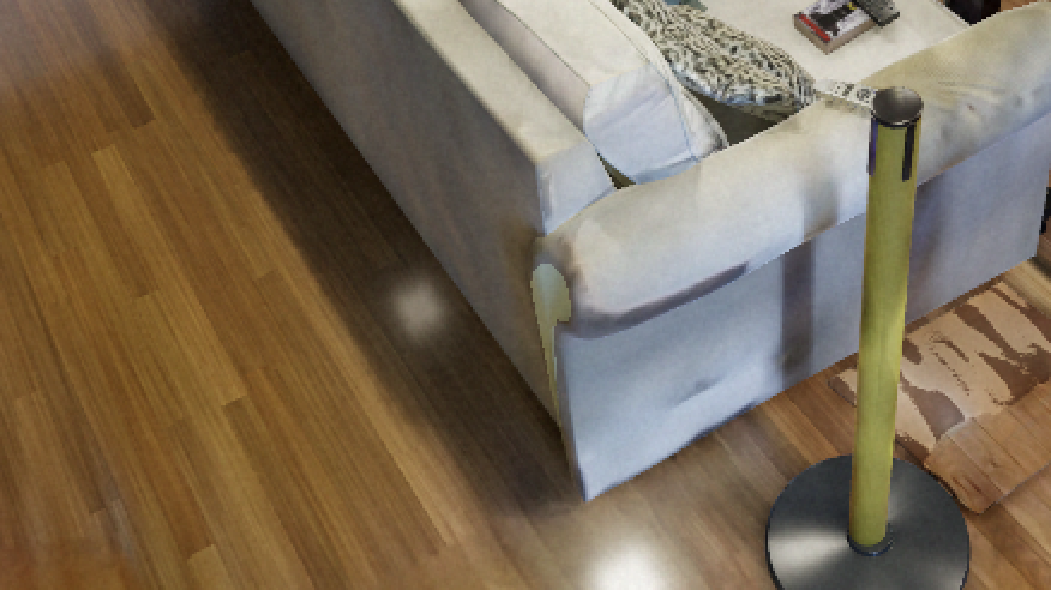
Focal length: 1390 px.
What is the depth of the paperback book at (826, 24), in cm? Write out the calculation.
Physical size ≈ 11.7 cm
Opposite edges: (806, 37), (856, 7)
Size in the image = √((856 − 806)² + (37 − 7)²) = 58 px
Depth = focal length × physical size / size in the image = 1390 × 11.7 / 58 = 280.4 cm
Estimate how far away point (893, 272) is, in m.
1.91
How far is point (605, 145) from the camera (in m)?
2.11
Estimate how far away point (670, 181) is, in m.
2.19
